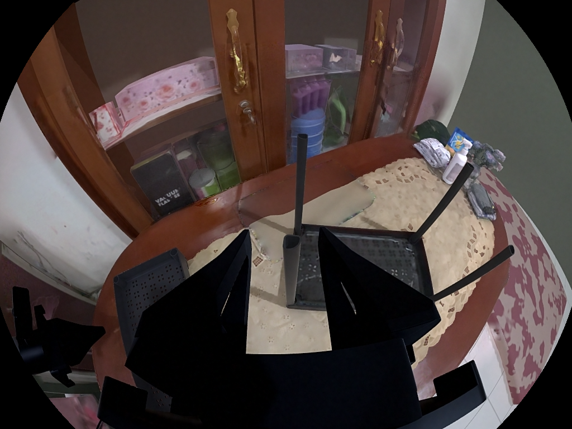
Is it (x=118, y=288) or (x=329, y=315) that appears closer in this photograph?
(x=329, y=315)

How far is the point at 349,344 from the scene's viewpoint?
6.5 cm

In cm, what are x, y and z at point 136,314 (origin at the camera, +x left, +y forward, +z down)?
(28.1, 28.4, 18.8)

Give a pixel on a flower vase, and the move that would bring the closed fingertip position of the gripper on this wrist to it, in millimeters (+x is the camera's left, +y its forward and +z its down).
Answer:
(487, 161), offset (-656, 312, -186)

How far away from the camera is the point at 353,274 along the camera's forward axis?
64 mm

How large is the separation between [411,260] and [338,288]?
0.38 meters

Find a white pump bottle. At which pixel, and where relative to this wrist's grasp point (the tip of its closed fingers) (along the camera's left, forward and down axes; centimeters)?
(460, 159), offset (-52.2, 33.3, -17.7)

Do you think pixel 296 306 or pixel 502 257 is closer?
pixel 502 257

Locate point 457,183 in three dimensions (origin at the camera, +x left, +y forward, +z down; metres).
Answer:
(-0.276, 0.252, -0.050)

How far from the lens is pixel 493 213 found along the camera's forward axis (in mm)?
437

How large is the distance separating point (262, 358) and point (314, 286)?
34.5 cm

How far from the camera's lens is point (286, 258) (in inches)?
6.44

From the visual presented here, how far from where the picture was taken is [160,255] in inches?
13.11

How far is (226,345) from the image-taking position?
0.200 ft

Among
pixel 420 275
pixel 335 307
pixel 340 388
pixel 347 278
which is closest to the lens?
pixel 340 388

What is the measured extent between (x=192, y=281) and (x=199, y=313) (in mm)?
17

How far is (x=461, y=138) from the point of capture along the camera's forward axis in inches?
21.76

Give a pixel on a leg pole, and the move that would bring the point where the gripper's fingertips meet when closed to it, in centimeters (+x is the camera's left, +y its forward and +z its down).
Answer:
[457, 286], offset (-26.2, 10.8, 9.8)

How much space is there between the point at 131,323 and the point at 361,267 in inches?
16.47

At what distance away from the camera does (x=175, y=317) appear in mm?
44
